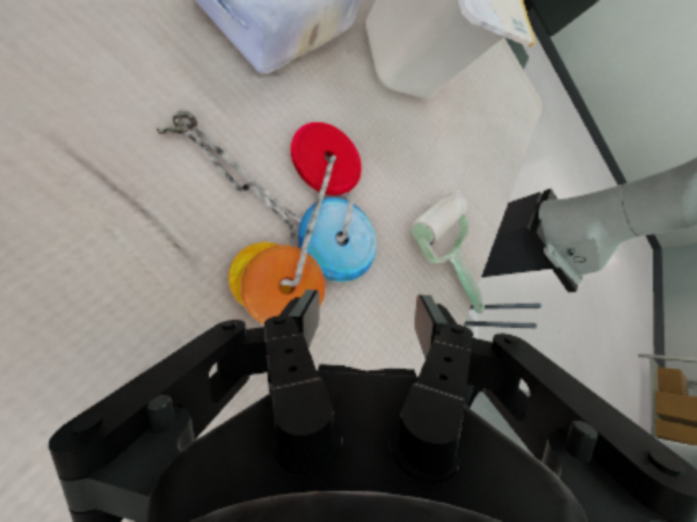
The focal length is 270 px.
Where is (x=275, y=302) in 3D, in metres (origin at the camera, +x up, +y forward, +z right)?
(-0.042, 0.271, -0.072)

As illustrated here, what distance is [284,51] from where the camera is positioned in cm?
31.8

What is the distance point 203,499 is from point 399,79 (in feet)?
1.640

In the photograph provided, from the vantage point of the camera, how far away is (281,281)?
0.918 ft

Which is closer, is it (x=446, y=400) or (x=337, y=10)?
(x=446, y=400)

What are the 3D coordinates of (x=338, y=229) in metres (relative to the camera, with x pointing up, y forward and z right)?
(0.039, 0.336, -0.010)

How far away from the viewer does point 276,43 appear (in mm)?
297

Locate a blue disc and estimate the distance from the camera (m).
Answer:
(322, 237), 0.323 m

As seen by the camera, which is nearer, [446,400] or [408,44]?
[446,400]

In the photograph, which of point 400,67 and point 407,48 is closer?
point 407,48

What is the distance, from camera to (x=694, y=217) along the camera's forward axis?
43.5 cm

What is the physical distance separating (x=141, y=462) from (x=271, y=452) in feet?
0.102

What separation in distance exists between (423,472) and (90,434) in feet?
0.233

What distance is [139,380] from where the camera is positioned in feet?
0.253

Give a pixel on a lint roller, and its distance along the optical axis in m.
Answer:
[423,230], 0.386 m

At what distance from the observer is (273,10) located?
0.887ft

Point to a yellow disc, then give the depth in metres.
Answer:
(257, 247), 0.284 metres

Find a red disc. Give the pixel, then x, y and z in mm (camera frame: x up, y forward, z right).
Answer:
(314, 134), at (159, 341, -41)

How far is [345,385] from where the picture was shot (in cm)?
7.7

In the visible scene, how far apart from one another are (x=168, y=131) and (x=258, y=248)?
0.455 ft

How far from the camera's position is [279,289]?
0.276 metres
